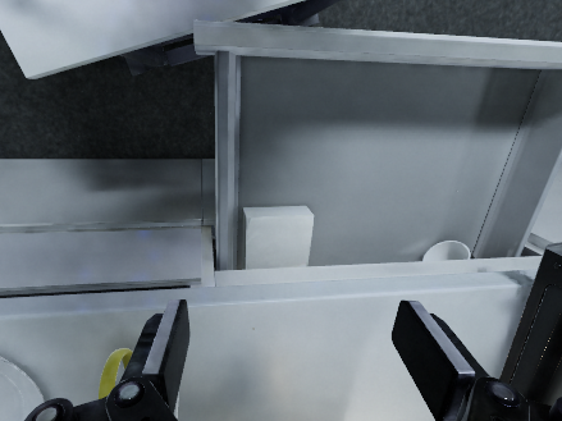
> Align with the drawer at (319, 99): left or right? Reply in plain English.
Confirmed: right.
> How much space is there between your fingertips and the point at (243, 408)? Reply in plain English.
My estimate: 37.1 cm.
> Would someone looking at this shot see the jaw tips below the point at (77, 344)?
No.
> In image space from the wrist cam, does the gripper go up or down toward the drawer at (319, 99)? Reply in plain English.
Shift up.
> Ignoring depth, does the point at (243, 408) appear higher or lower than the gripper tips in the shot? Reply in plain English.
The point at (243, 408) is lower in the shot.
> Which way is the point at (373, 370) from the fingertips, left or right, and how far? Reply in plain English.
15.4 cm right, roughly.
